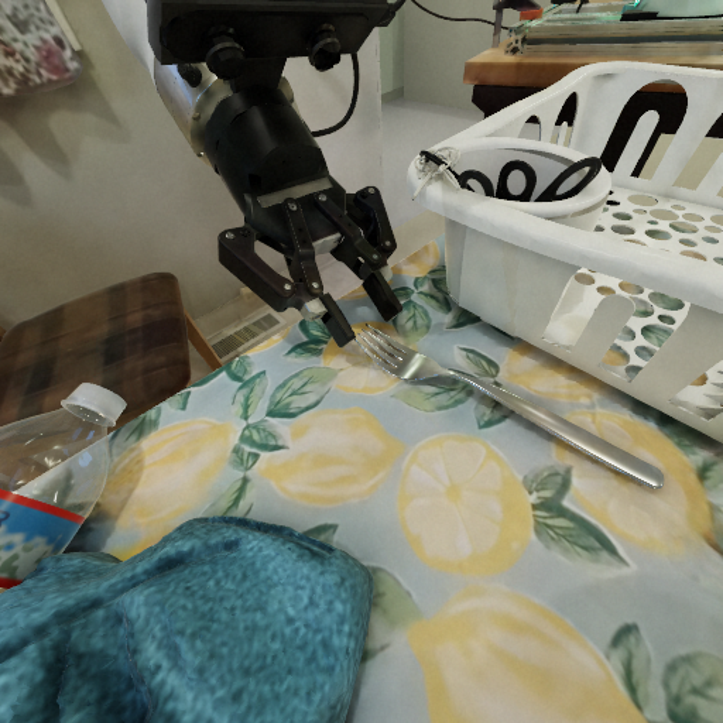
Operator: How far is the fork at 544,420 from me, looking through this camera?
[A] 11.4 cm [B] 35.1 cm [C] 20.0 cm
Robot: C
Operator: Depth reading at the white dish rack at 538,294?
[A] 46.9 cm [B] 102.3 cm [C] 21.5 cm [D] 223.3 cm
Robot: C
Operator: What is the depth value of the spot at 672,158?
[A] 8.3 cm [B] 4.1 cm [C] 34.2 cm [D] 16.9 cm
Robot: C
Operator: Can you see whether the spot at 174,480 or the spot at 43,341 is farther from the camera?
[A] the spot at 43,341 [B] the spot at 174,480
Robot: A
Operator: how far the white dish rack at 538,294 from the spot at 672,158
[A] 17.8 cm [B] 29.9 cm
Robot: B
